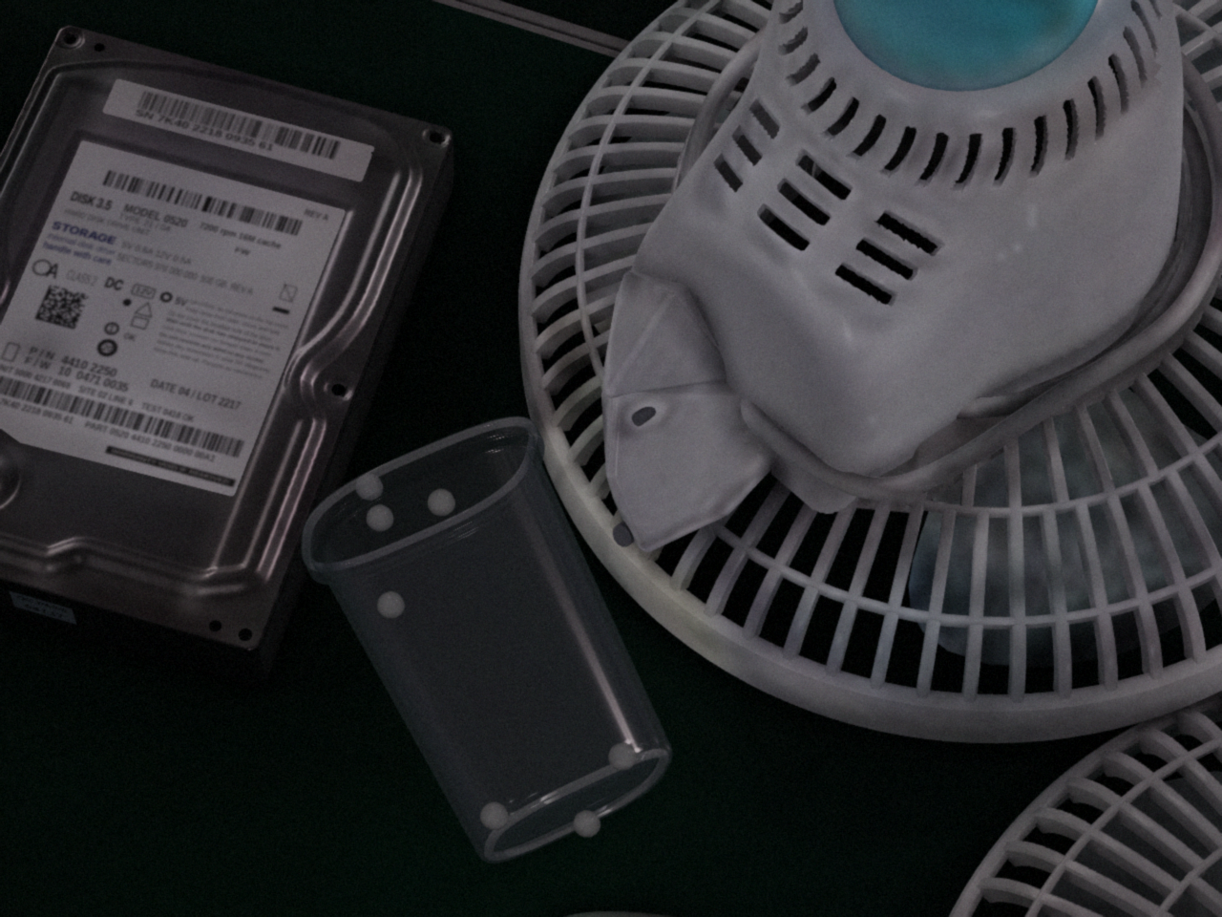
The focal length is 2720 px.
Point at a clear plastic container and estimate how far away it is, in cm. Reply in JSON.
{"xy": [452, 639], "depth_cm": 57.2}
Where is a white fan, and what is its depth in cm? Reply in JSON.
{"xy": [908, 340], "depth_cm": 54.4}
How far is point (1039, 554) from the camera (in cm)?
60.8
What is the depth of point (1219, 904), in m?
0.555
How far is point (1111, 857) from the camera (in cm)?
57.1
